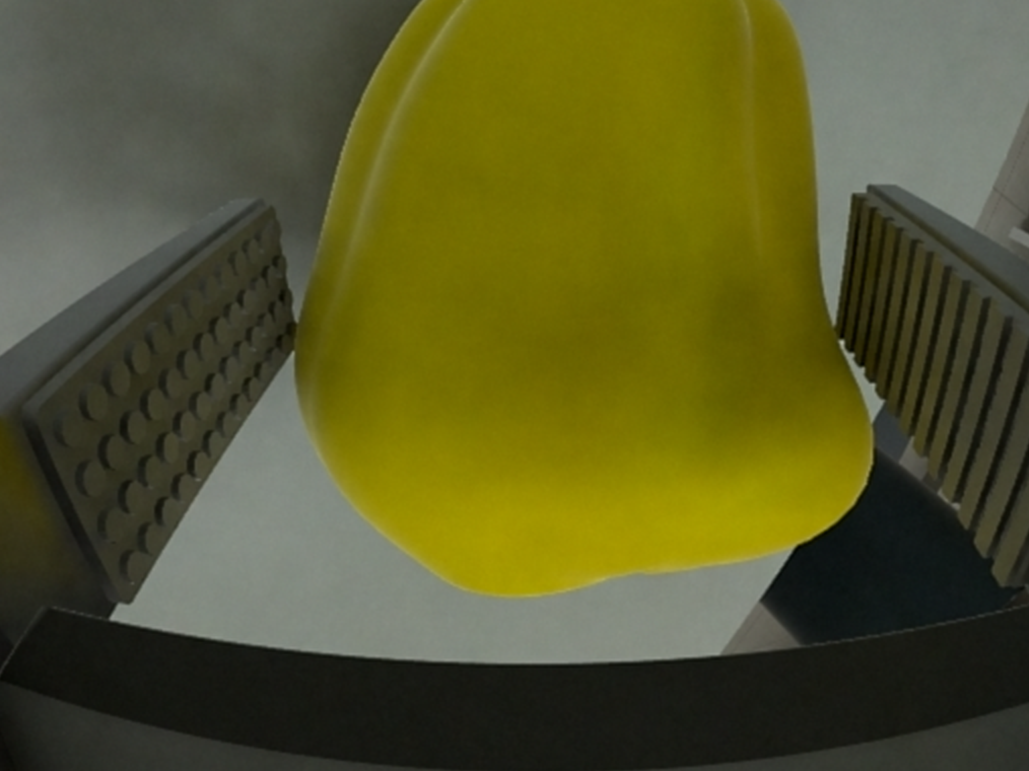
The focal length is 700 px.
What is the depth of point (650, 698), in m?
0.02
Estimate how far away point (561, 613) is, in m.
0.23
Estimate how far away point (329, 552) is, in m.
0.17
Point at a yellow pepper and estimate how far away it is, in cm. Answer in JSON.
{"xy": [640, 191], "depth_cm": 6.0}
